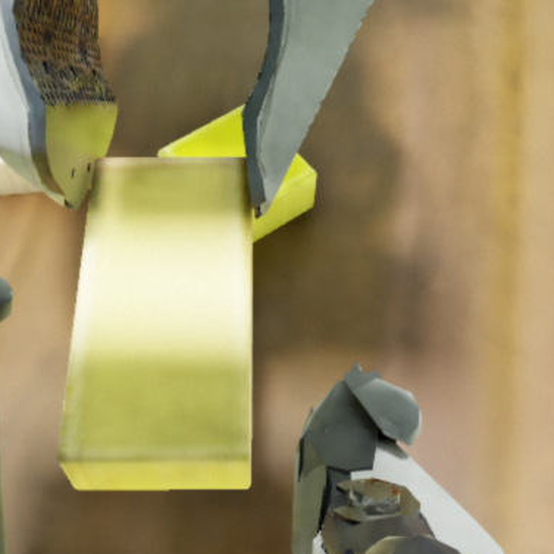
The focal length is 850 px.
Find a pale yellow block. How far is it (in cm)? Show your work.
Position in the image: (146, 290)
Opposite edges: (154, 489), (156, 157)
Apparent size = sqrt((156 - 154)^2 + (489 - 157)^2) = 332 px
Real size: about 6.1 cm
Depth = focal length * real size / apparent size = 850 * 6.1 / 332 = 15.6 cm
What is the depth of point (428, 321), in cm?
21.3
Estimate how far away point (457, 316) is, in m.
0.214
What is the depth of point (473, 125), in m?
0.246
